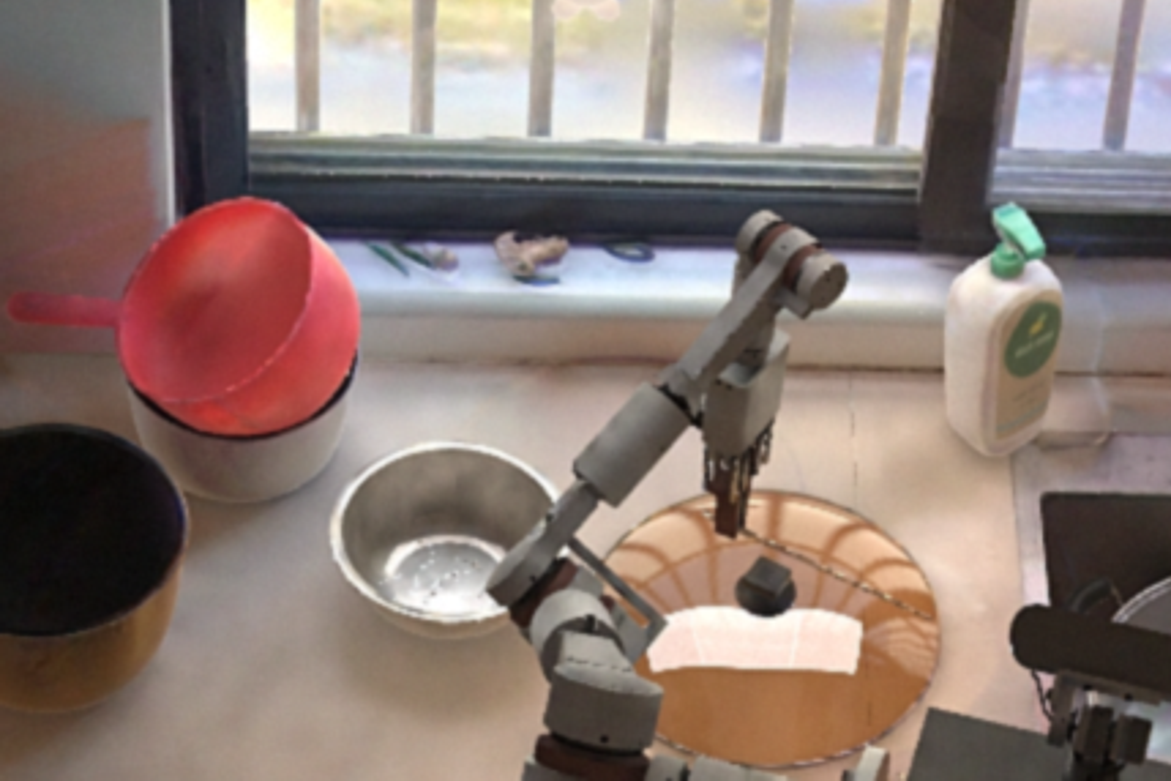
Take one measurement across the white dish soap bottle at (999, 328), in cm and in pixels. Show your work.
Real span ≈ 10.5 cm
Edges: (944, 323), (1061, 335)
Span in the image = √((1061 − 944)² + (335 − 323)²) = 118 px
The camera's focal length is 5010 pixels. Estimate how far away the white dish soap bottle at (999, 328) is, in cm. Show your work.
Distance = focal length × real span ÷ span in the image = 5010 × 10.5 ÷ 118 = 445.8 cm
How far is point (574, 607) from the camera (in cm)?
397.5
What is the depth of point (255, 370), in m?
4.464
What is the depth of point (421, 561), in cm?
442.1
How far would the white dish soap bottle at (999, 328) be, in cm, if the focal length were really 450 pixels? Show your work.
Distance = focal length × real span ÷ span in the image = 450 × 10.5 ÷ 118 = 40.0 cm
